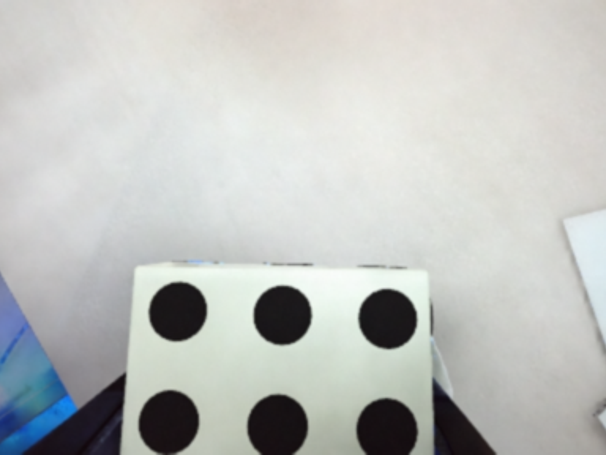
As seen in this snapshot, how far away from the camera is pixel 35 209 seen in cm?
15.6

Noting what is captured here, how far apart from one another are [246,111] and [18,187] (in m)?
0.09

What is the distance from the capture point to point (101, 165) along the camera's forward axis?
15.7 centimetres

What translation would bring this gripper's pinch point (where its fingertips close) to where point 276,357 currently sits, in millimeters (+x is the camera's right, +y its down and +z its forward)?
(-2, -10, -31)

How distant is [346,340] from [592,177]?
0.13m

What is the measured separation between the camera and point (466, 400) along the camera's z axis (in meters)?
0.14

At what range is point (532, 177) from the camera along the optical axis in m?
0.15

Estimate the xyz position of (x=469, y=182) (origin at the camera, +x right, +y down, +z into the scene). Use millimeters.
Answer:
(64, -17, 149)

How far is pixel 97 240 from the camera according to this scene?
154 mm

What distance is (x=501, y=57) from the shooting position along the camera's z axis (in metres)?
0.15

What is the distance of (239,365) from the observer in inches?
2.88

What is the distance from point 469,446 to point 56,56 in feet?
0.64

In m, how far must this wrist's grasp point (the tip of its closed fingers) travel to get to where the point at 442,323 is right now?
0.07

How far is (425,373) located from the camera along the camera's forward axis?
71 mm

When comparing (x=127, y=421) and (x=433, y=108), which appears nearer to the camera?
(x=127, y=421)

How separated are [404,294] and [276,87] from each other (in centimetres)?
11.2

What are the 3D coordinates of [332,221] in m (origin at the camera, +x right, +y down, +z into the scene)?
(0.011, -0.002, 0.150)

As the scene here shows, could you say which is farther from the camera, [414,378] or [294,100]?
[294,100]

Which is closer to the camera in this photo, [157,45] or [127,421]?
[127,421]

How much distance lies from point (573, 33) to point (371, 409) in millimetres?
168

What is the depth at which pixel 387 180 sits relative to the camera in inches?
5.93

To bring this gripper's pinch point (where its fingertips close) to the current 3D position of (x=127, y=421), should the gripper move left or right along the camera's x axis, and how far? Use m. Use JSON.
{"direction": "left", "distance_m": 0.029}

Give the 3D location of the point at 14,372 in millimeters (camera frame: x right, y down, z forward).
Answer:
(-634, 319, 896)

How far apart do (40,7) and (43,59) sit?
23 mm

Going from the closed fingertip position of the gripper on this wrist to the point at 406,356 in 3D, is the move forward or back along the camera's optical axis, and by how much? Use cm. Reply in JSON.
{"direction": "back", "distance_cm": 3.2}
